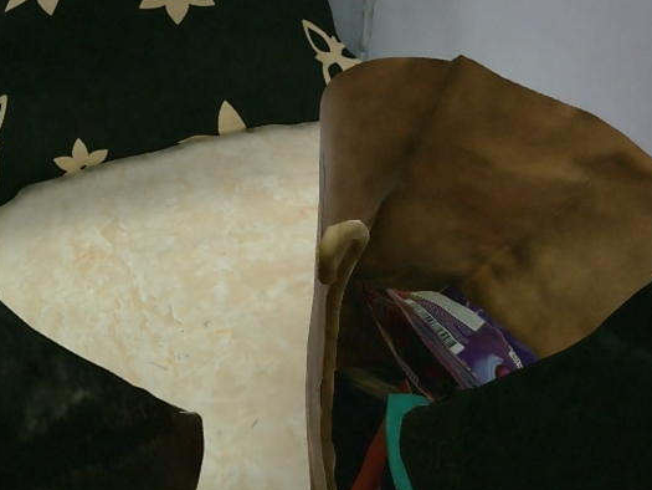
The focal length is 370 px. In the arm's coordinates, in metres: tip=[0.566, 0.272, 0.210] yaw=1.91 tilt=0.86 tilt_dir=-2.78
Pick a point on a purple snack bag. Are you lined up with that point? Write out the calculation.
Purple snack bag: at (484, 346)
Where the gripper would land, going straight down: (287, 471)
Error right in the image ≈ 0.099 m
Error up in the image ≈ 0.043 m
Image right, in the arm's axes = (cos(yaw), sin(yaw)) = (cos(1.91), sin(1.91)) = (-0.333, 0.943)
Image up, in the arm's axes = (-sin(yaw), cos(yaw)) = (-0.943, -0.333)
Move = error right * image right + error up * image up = 0.099 * (-0.333, 0.943) + 0.043 * (-0.943, -0.333) = (-0.074, 0.079) m
Goal = tip + move = (0.566, 0.272) + (-0.074, 0.079) = (0.492, 0.351) m
Distance to move = sqrt((-0.074)^2 + 0.079^2) = 0.108 m
Lined up (within 0.02 m)? 0.108 >= 0.02, so no
